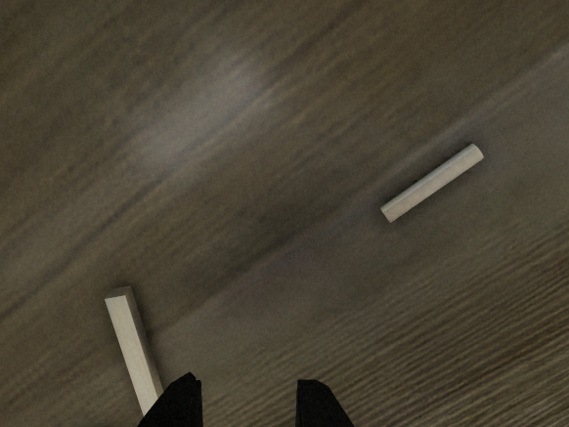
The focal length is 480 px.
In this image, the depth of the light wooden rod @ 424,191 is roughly 0.210 m.
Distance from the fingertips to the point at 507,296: 0.142 m.
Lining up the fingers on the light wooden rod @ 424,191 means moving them 0.075 m right and 0.067 m up.
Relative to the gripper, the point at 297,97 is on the right.
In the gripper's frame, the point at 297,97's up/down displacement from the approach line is 0.106 m up.
